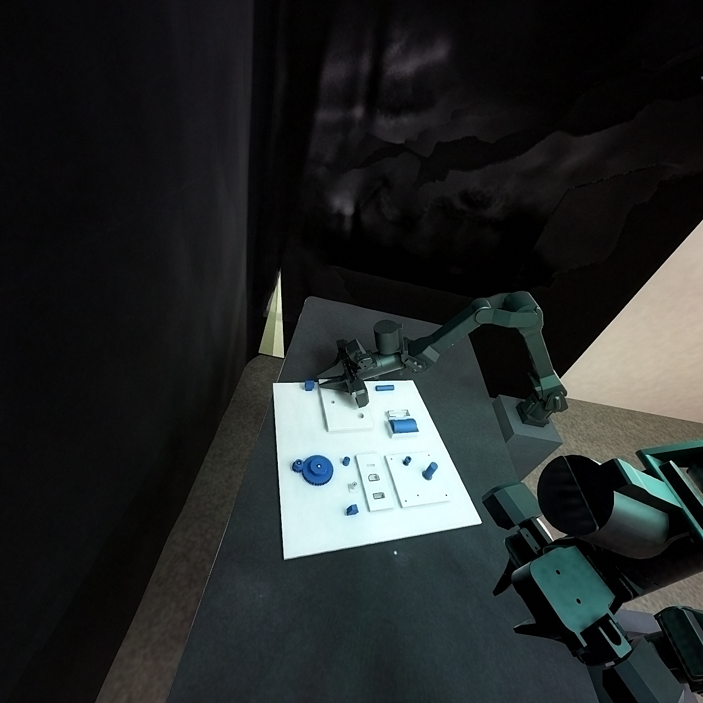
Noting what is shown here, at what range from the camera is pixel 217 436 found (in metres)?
1.606

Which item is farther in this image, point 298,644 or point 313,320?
point 313,320

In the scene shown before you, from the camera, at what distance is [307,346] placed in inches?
36.60

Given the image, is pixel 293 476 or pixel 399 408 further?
pixel 399 408

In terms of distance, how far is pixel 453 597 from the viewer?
20.98 inches

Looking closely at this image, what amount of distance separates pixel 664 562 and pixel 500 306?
566 mm

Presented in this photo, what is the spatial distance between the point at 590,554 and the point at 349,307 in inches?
37.18

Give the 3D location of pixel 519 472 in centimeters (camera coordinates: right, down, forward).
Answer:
(50.1, 36.0, 96.0)

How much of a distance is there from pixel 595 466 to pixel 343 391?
0.586 m

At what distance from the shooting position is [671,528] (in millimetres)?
220

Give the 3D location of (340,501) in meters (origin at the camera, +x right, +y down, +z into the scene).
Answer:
(-0.020, 0.282, 0.607)

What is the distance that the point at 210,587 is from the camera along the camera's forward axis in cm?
47.6

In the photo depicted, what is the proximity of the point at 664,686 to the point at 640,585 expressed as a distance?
77 millimetres

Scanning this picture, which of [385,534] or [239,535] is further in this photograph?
[385,534]

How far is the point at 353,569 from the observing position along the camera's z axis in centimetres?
53.2

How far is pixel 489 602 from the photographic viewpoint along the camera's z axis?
1.766 feet

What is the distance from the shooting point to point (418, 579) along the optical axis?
0.542 m
